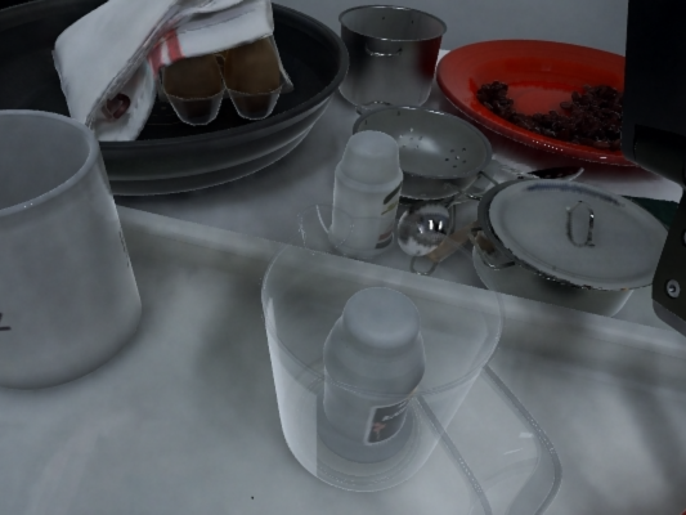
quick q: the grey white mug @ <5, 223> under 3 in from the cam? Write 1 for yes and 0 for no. 0
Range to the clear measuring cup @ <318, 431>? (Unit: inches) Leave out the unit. 6.7
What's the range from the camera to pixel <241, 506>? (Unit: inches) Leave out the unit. 7.7
